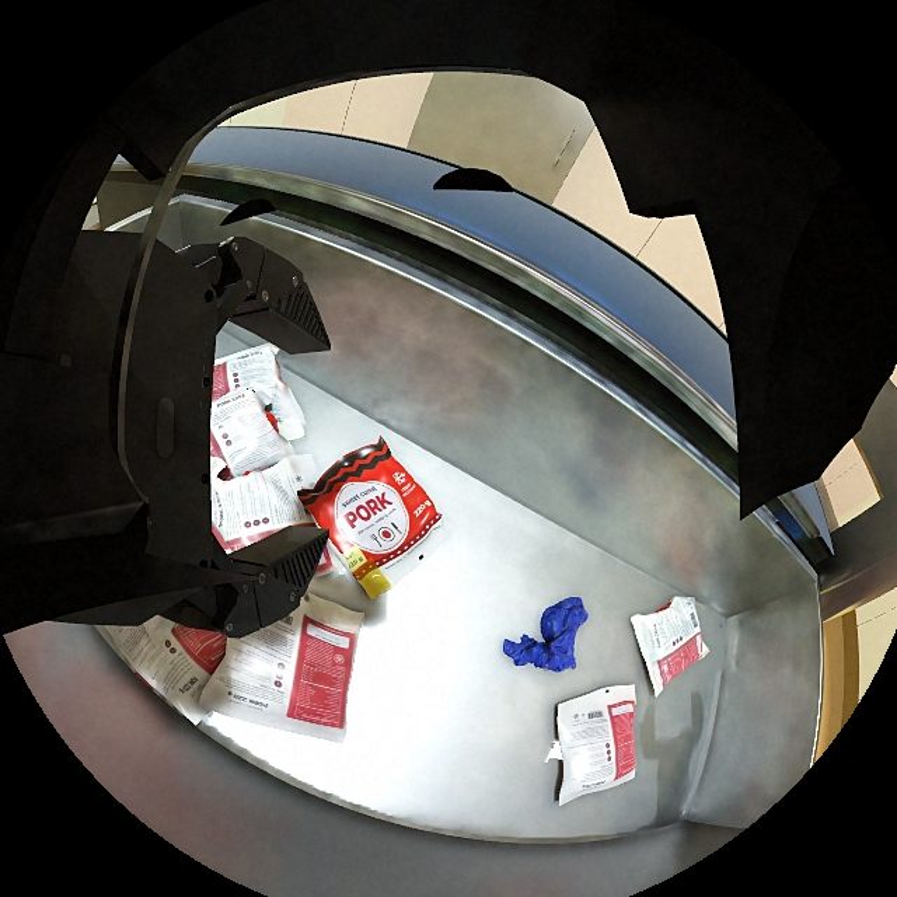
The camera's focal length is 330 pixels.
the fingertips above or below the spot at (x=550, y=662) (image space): above
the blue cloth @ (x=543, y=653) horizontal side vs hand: right
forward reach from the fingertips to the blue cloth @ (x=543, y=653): 0.149 meters
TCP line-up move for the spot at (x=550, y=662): 0.197 meters right, then 0.270 meters down
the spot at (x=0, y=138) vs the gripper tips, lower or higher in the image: higher
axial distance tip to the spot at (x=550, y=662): 0.148 meters
